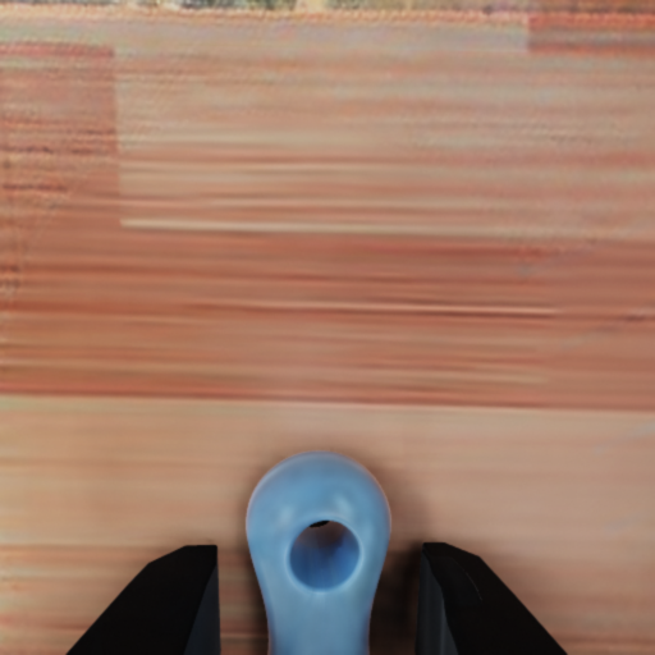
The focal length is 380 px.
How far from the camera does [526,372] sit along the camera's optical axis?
7.0 cm

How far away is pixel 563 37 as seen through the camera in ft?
0.211

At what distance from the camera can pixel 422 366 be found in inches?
2.77

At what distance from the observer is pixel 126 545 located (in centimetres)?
7.4

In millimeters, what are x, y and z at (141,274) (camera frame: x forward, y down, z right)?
(69, -10, -34)

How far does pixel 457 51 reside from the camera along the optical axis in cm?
6.5

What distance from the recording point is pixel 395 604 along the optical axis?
0.075 m

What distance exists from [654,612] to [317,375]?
3.22 inches

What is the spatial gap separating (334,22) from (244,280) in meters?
0.046

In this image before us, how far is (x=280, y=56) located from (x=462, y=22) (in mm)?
31

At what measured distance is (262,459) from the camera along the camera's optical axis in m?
0.072

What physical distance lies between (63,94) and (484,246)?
78mm

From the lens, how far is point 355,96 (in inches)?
2.58

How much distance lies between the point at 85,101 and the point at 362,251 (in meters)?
0.054

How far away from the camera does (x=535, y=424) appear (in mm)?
71

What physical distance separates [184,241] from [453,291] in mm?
49

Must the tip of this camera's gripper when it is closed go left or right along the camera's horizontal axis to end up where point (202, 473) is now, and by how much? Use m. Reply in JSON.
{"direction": "left", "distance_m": 0.023}

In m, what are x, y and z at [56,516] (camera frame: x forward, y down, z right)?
(0.074, 0.037, -0.052)

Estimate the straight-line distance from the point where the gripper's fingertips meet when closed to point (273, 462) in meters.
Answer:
0.026

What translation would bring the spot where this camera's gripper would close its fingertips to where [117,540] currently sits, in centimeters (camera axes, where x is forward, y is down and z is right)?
(0.4, -0.9, -4.0)

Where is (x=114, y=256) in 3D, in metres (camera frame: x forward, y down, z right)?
(0.069, -0.013, -0.038)
